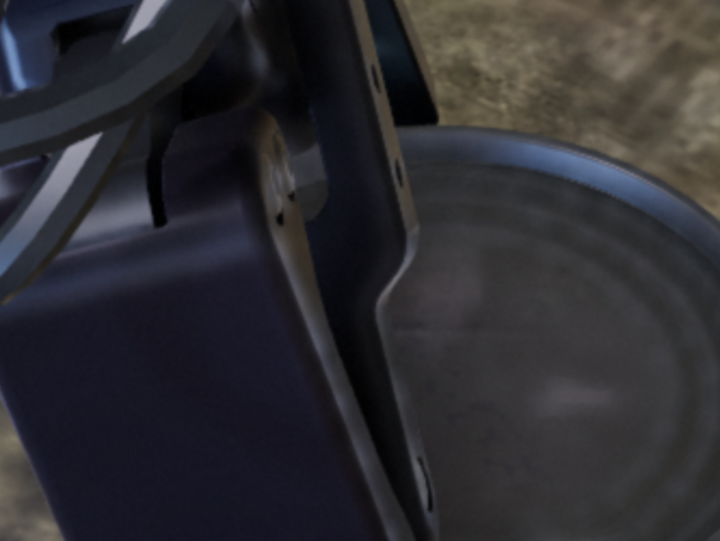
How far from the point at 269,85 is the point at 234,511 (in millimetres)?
41

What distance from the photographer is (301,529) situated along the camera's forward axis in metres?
0.489

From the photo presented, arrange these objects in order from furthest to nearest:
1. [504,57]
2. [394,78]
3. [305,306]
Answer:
[504,57] → [394,78] → [305,306]

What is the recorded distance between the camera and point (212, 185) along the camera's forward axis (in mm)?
470

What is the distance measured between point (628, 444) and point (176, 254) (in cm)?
11.8

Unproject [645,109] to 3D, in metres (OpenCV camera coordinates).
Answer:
(0.040, -0.022, 0.773)

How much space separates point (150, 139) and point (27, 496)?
0.796 feet

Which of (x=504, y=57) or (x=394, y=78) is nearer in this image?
(x=394, y=78)

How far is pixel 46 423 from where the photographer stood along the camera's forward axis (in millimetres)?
480

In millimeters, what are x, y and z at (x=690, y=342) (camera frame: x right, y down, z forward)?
(35, 8, 588)

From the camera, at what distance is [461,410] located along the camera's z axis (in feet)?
1.904

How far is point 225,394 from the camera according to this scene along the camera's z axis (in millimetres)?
479

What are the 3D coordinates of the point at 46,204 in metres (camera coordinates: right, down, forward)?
(-0.024, -0.005, 0.430)

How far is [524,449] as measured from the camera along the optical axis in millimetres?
577

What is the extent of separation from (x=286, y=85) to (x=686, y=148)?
0.264m

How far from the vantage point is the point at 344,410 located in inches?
19.11

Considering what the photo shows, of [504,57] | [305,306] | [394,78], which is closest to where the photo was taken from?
[305,306]

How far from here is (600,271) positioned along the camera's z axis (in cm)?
59.5

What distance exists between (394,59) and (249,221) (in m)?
0.142

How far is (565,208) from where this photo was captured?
23.69 inches

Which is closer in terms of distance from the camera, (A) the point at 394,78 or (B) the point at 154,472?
(B) the point at 154,472

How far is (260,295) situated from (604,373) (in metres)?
0.118
